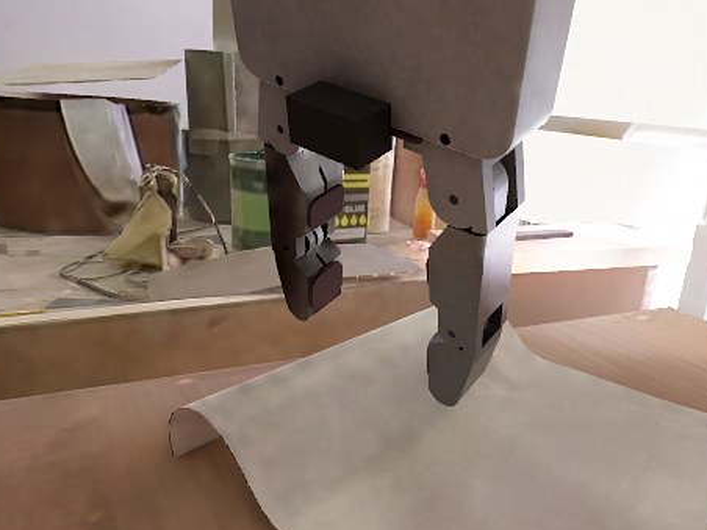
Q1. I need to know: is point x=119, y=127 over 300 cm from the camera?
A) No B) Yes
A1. A

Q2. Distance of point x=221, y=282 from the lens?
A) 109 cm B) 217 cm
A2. A

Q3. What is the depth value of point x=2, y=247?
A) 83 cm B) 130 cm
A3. B

